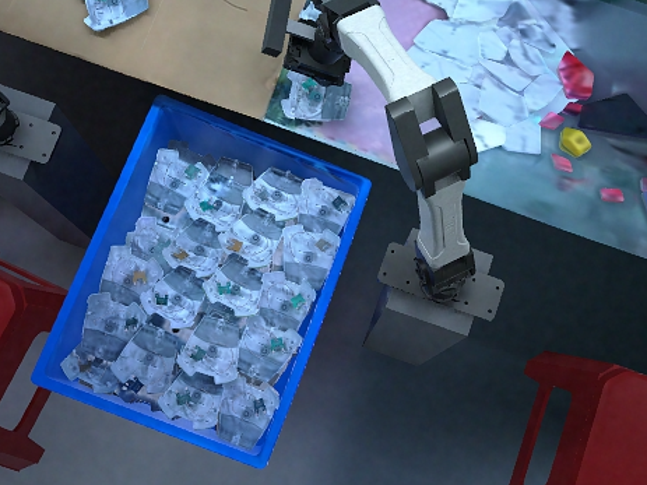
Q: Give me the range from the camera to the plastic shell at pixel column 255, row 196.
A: 1.68 m
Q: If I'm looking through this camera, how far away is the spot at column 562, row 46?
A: 1.60 m
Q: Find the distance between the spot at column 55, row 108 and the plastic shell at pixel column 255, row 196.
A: 0.37 m
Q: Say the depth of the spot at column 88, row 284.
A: 1.60 m
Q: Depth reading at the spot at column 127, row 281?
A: 1.66 m
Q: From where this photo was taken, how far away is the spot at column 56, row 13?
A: 1.60 m
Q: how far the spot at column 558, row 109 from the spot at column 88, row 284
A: 0.85 m
